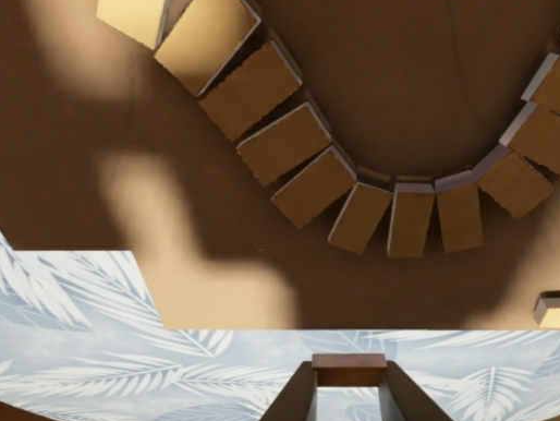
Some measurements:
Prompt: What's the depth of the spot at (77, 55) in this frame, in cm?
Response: approx. 7.3 centimetres

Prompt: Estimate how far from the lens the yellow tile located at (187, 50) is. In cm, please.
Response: approx. 6.3 centimetres

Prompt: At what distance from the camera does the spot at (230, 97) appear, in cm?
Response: approx. 6.6 centimetres

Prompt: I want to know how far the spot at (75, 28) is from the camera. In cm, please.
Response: approx. 7.0 centimetres

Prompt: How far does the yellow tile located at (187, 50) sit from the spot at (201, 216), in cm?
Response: approx. 4.0 centimetres

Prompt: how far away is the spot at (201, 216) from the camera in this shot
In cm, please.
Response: approx. 8.8 centimetres

